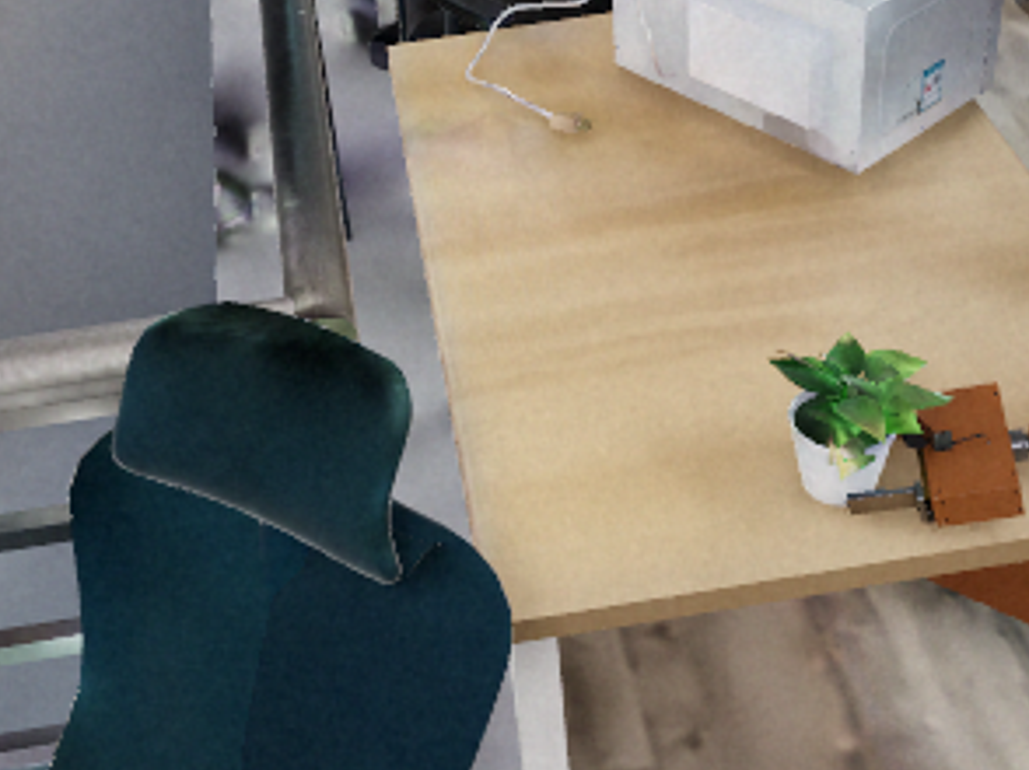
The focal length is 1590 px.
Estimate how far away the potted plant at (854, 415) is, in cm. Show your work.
Physical span ≈ 14.7 cm
Edges: (791, 437), (930, 390)
Span in pixels = √((930 - 791)² + (437 - 390)²) = 147 px
Distance = focal length × physical span / span in pixels = 1590 × 14.7 / 147 = 159.0 cm
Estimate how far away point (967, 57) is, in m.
2.191
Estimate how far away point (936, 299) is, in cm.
194.6
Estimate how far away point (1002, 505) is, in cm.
161.0
